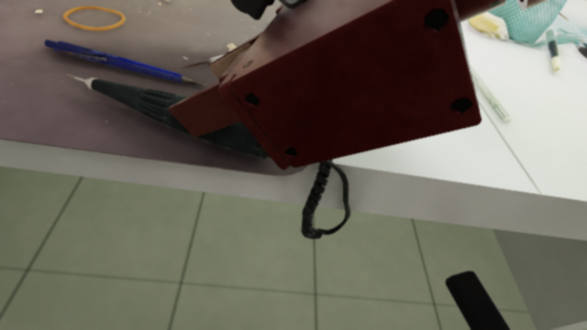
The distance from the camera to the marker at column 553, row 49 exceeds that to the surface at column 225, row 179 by 22.5 cm.
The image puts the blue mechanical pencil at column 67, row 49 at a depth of 25.8 cm.
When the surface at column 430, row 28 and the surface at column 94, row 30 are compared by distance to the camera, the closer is the surface at column 430, row 28.
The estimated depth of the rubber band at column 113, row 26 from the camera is 30.0 cm.
